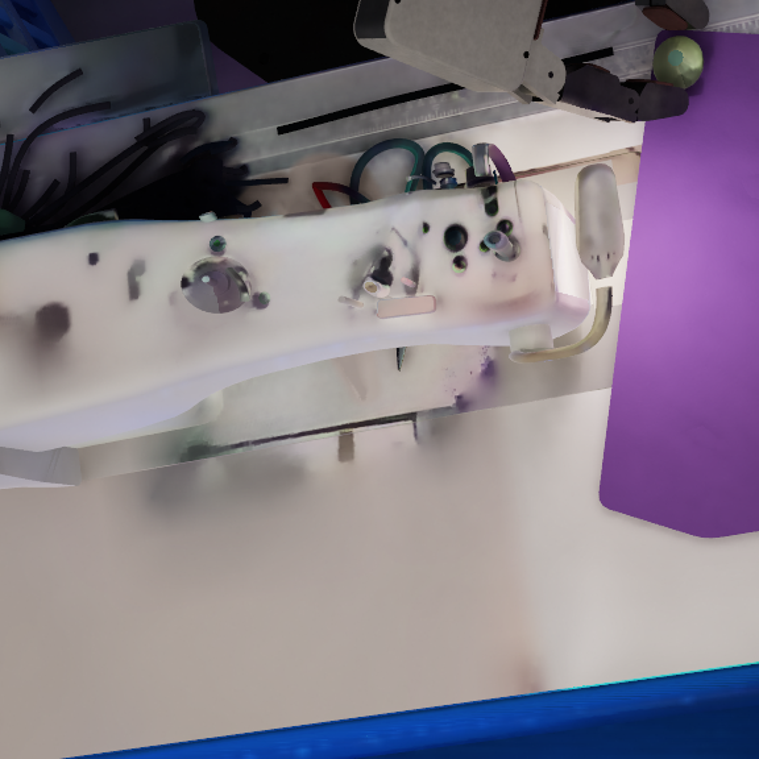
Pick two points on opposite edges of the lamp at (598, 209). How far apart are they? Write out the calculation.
True size: about 8.1 cm
Edges: (596, 163), (602, 279)
Apparent size = sqrt((602 - 596)^2 + (279 - 163)^2) = 116 px
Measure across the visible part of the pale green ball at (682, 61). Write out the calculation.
True size: about 3.8 cm
Edges: (654, 52), (702, 69)
Apparent size = sqrt((702 - 654)^2 + (69 - 52)^2) = 51 px
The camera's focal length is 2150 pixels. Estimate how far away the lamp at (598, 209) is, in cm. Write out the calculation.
Depth = focal length * true size / apparent size = 2150 * 8.1 / 116 = 150.1 cm
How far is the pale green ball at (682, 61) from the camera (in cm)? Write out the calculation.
Depth = focal length * true size / apparent size = 2150 * 3.8 / 51 = 160.2 cm
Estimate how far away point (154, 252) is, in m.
1.530
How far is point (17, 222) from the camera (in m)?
1.765
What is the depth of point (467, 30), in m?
1.476
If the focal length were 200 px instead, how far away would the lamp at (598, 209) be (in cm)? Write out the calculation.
Depth = focal length * true size / apparent size = 200 * 8.1 / 116 = 14.0 cm
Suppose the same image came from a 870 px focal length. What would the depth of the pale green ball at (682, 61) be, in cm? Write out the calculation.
Depth = focal length * true size / apparent size = 870 * 3.8 / 51 = 64.8 cm
